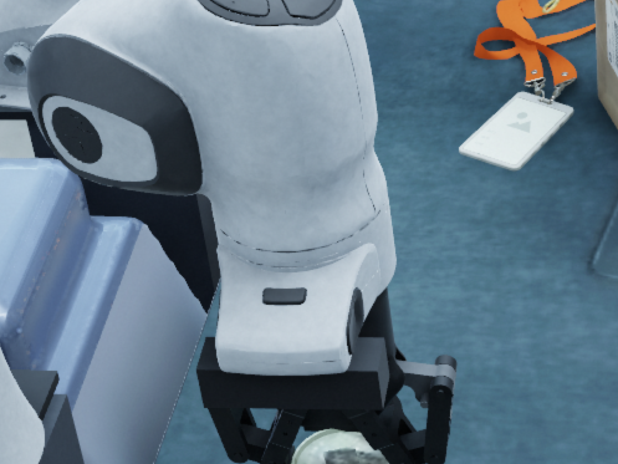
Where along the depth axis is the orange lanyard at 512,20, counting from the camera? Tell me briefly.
Somewhere near 1.82 m.
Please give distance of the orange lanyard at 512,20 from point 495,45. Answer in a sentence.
I'd say 0.04 m.
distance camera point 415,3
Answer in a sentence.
I'd estimate 1.87 m.
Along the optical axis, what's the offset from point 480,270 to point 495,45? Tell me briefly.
0.25 m.
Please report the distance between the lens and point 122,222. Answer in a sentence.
It's about 1.74 m away.
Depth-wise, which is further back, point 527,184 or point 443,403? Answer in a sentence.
It would be point 527,184.
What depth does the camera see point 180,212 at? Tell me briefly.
1.85 m.
